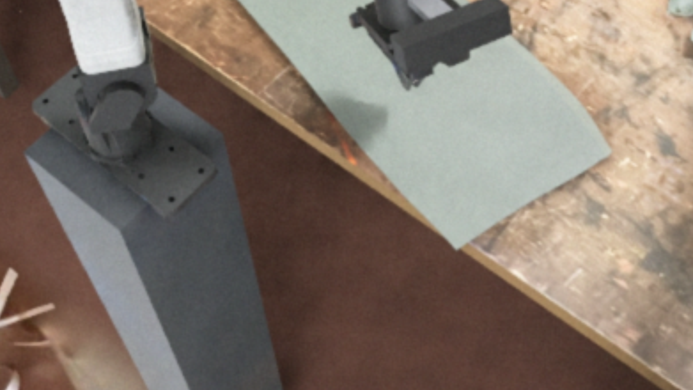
Is the point at x=286, y=36 in front of the point at x=332, y=321, as seen from the camera? (Y/N)
Y
Need to know the nearer one: the point at x=75, y=319 or the point at x=440, y=190. Use a full sentence.
In the depth comparison of the point at x=75, y=319 and the point at x=440, y=190, the closer one is the point at x=440, y=190.
What depth would a depth sensor at the camera report for the point at x=77, y=7 in m? No need to be exact. Use a full sentence.
Measured from the camera, the point at x=77, y=7 is 0.84 m away.
What's the length of the vector from the point at x=75, y=319 to the point at x=210, y=176 in m? No need to be exact. Use a full sentence.
The distance separating the point at x=75, y=319 and the point at x=210, y=176 is roughly 0.93 m.
How far back from the lens is the point at x=507, y=121 in m? No need to be exact. Use a full sentence.
The depth of the point at x=507, y=121 is 1.03 m.
distance from camera to the point at x=210, y=176 in m? No need to be exact. Use a full sentence.
The point at x=210, y=176 has a depth from the camera of 1.00 m.
